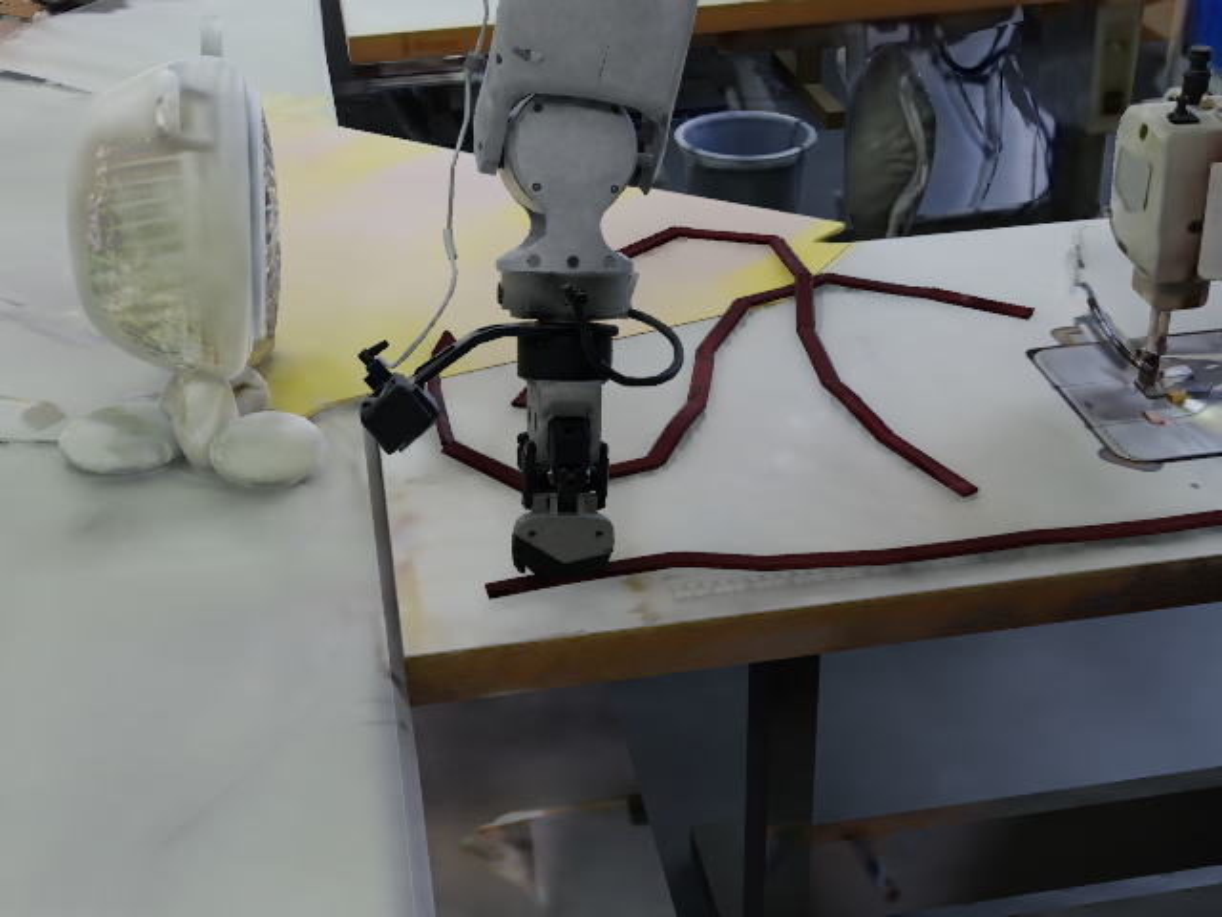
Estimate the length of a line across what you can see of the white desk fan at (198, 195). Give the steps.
Physical span ≈ 31.8 cm
Opposite edges: (191, 464), (204, 15)
Apparent span = √((204 − 191)² + (464 − 15)²) = 449 px
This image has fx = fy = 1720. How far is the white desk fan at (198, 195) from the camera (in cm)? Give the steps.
Distance = focal length × physical span / apparent span = 1720 × 31.8 / 449 = 121.8 cm
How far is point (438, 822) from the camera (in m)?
1.286
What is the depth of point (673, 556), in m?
1.057
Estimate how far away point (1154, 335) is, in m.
1.259
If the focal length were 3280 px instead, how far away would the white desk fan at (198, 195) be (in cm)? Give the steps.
Distance = focal length × physical span / apparent span = 3280 × 31.8 / 449 = 232.3 cm
